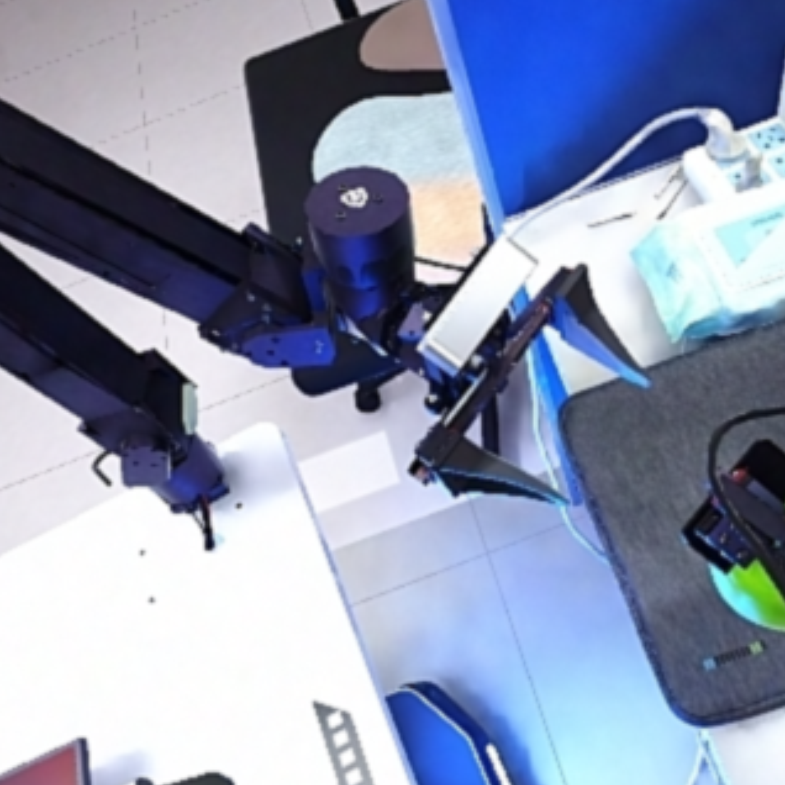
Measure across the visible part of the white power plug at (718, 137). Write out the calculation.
Real span ~ 6.2 cm
Edge pixels: (696, 109), (736, 160)
Span in pixels = sqrt((736 - 696)**2 + (160 - 109)**2) = 65 px
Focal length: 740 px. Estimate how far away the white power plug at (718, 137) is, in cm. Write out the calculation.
Distance = focal length * real span / span in pixels = 740 * 6.2 / 65 = 70.6 cm
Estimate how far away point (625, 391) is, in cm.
61.7
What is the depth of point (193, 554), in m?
0.663
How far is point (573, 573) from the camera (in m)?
1.353
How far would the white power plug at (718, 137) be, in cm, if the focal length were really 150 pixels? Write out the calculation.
Distance = focal length * real span / span in pixels = 150 * 6.2 / 65 = 14.3 cm
